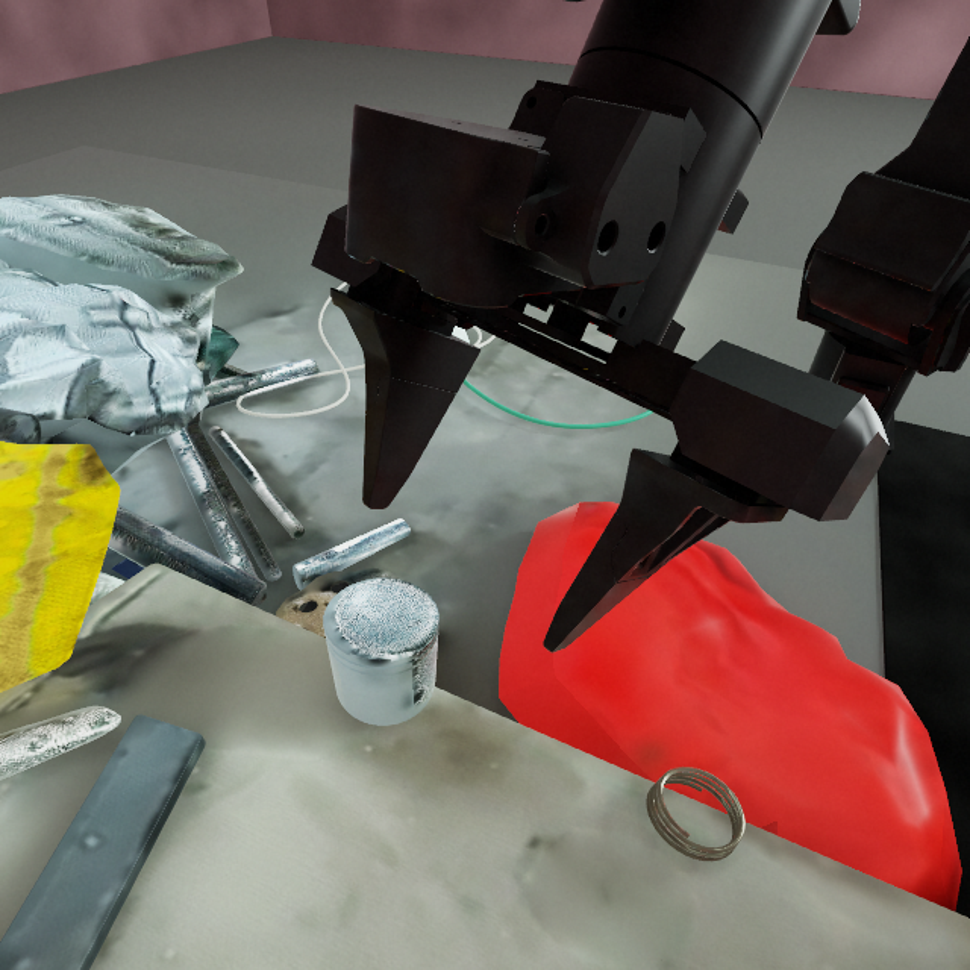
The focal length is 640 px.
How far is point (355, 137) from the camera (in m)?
0.138
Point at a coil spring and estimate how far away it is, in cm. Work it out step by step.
Location: (688, 849)
Endpoints: (671, 846), (721, 780)
Apparent size = √((721 - 671)² + (846 - 780)²) = 83 px
Physical size ≈ 4.2 cm
Distance = focal length · physical size / apparent size = 640 · 4.2 / 83 = 32.4 cm
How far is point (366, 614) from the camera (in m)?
0.352
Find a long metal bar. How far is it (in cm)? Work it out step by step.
Location: (209, 506)
Endpoints: (203, 518), (239, 498)
Apparent size = √((239 - 203)² + (518 - 498)²) = 41 px
Physical size ≈ 4.2 cm
Distance = focal length · physical size / apparent size = 640 · 4.2 / 41 = 65.6 cm
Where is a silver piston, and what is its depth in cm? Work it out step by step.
Location: (381, 669)
Endpoints: (381, 577), (381, 725)
Apparent size = 725 - 577 = 148 px
Physical size ≈ 8.4 cm
Distance = focal length · physical size / apparent size = 640 · 8.4 / 148 = 36.3 cm
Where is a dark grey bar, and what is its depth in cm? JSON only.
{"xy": [90, 866], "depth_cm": 30.0}
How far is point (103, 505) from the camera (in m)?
0.386
